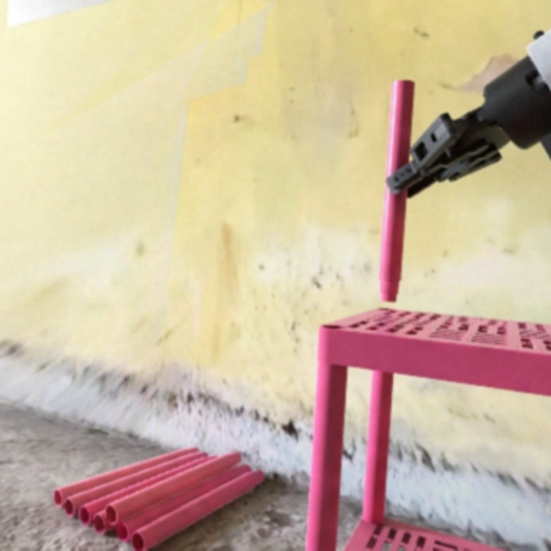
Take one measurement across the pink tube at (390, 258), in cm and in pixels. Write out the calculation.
True span ~ 11.8 cm
Opposite edges: (388, 301), (395, 195)
Span in pixels = sqrt((395 - 388)**2 + (301 - 195)**2) = 106 px
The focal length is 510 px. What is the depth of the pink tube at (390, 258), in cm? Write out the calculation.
Distance = focal length * true span / span in pixels = 510 * 11.8 / 106 = 56.8 cm
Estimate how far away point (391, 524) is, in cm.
59.5
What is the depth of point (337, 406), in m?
0.405
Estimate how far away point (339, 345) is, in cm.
39.9
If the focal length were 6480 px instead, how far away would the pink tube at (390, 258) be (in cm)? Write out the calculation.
Distance = focal length * true span / span in pixels = 6480 * 11.8 / 106 = 721.4 cm
